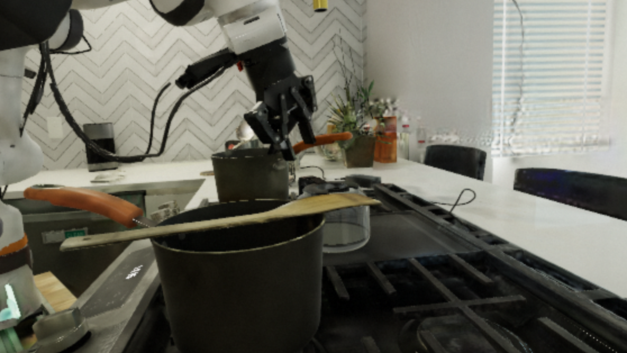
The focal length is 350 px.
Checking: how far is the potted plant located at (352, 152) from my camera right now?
About 153.3 centimeters.
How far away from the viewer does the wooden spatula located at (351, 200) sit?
About 38.8 centimeters.
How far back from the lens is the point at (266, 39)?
About 40.2 centimeters.
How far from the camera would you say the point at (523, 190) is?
About 123.2 centimeters.
